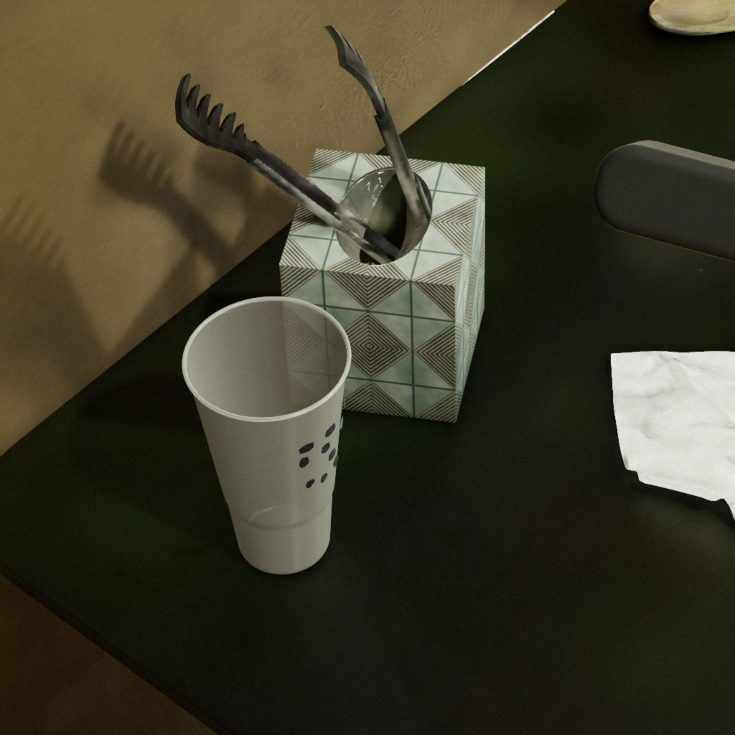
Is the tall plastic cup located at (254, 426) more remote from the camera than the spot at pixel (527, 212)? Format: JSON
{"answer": false}

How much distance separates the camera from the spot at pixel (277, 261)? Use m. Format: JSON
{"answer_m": 1.74}

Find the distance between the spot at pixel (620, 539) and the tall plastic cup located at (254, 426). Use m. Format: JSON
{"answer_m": 0.28}

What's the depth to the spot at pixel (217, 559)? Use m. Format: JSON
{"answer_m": 1.56}

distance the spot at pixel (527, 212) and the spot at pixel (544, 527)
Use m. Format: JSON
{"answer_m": 0.29}

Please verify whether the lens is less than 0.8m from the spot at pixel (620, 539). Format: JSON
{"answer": false}

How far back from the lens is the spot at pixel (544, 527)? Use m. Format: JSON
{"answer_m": 1.57}

